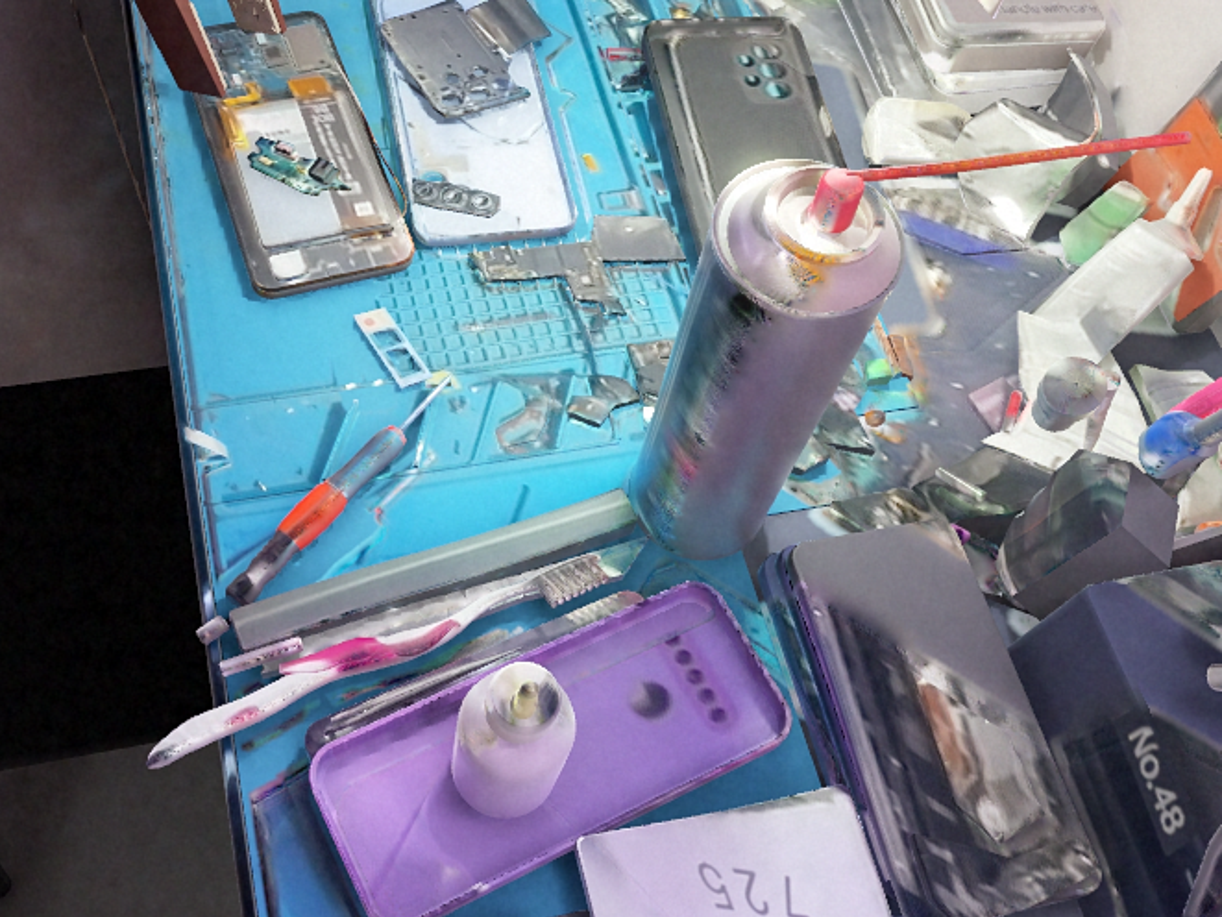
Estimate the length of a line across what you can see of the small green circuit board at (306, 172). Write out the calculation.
Physical span: about 4.2 cm
Edges: (260, 150), (343, 190)
Span in pixels = sqrt((343 - 260)^2 + (190 - 150)^2) = 92 px
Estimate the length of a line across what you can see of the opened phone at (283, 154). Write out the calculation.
Physical span: about 7.5 cm
Edges: (216, 175), (369, 128)
Span in pixels = sqrt((369 - 216)^2 + (175 - 128)^2) = 160 px
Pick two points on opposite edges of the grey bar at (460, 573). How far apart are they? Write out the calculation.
Physical span: about 16.1 cm
Edges: (240, 647), (635, 515)
Span in pixels = sqrt((635 - 240)^2 + (647 - 515)^2) = 416 px
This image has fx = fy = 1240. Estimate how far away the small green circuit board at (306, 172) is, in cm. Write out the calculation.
Distance from the camera = focal length * physical span / span in pixels = 1240 * 4.2 / 92 = 56.6 cm
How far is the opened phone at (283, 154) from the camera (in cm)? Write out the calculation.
Distance from the camera = focal length * physical span / span in pixels = 1240 * 7.5 / 160 = 58.1 cm
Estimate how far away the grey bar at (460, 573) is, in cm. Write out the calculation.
Distance from the camera = focal length * physical span / span in pixels = 1240 * 16.1 / 416 = 48.0 cm
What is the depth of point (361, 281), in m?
0.549
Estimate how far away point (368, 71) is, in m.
0.606
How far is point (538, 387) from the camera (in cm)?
53.4
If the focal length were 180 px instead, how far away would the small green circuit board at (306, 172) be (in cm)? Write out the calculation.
Distance from the camera = focal length * physical span / span in pixels = 180 * 4.2 / 92 = 8.2 cm
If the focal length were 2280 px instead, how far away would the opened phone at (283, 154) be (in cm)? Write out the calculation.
Distance from the camera = focal length * physical span / span in pixels = 2280 * 7.5 / 160 = 106.9 cm
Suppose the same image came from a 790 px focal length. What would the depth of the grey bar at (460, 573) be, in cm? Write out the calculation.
Distance from the camera = focal length * physical span / span in pixels = 790 * 16.1 / 416 = 30.6 cm
